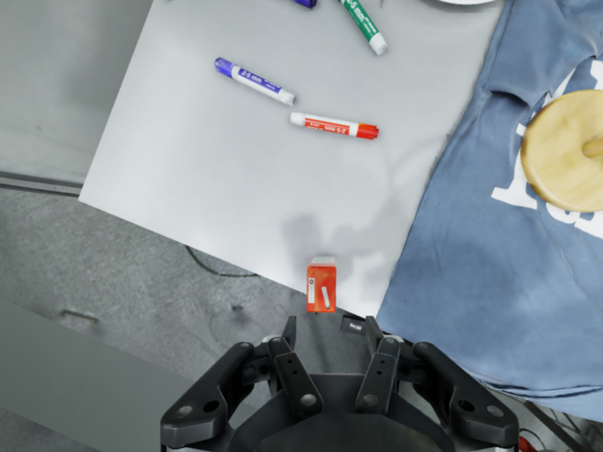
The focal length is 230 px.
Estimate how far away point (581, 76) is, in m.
0.31
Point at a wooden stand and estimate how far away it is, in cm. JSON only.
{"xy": [569, 156], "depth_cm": 30.3}
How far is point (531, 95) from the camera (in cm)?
28.4
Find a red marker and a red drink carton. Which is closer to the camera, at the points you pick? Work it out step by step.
Red marker: pixel (338, 128), depth ≈ 31.1 cm
Red drink carton: pixel (324, 274), depth ≈ 24.5 cm
Compare the depths: 24.5 < 31.1
Answer: red drink carton
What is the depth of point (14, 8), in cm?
56.1
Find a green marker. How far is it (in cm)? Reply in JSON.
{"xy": [368, 29], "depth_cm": 30.9}
